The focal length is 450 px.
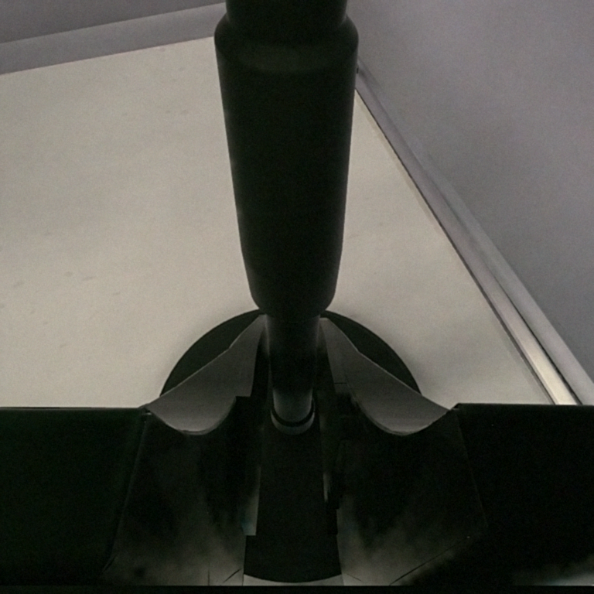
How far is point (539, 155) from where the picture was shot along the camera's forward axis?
0.802 ft

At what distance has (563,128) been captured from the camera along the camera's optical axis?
0.23 metres

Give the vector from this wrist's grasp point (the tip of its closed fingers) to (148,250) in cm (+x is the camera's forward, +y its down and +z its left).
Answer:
(10.1, -3.2, 8.0)

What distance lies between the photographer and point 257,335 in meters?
0.12

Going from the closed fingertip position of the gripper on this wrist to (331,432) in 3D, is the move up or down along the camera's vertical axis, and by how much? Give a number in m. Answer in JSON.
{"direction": "down", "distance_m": 0.023}

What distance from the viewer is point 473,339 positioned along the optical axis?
8.73 inches

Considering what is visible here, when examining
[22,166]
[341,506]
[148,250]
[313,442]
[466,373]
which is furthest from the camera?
[22,166]

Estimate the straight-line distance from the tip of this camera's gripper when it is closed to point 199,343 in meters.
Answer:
0.07

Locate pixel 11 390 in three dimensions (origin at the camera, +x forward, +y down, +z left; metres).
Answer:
(0.206, 0.043, 0.132)

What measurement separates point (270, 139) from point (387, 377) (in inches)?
2.30

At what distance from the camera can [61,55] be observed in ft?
1.10

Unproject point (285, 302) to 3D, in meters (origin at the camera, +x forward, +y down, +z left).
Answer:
(0.085, 0.001, 0.002)

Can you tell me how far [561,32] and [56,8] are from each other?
0.34 meters

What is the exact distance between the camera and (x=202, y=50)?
0.33 m

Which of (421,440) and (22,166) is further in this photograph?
(22,166)

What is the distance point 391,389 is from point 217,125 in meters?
0.25

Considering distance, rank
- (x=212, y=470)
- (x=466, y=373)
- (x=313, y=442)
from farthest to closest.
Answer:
(x=466, y=373) > (x=313, y=442) > (x=212, y=470)

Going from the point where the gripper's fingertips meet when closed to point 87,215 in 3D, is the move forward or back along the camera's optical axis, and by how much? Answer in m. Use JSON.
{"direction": "forward", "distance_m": 0.112}

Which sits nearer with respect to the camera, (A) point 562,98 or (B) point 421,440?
(B) point 421,440

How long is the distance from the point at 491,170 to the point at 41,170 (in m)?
0.28

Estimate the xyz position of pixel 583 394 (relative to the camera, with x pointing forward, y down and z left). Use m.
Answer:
(0.248, 0.054, -0.159)

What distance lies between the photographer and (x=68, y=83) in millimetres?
312

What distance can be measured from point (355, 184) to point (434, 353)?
0.373ft

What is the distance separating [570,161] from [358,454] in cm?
21.7

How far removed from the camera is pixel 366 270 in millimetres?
241

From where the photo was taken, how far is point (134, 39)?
345mm

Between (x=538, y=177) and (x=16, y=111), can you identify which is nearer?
(x=538, y=177)
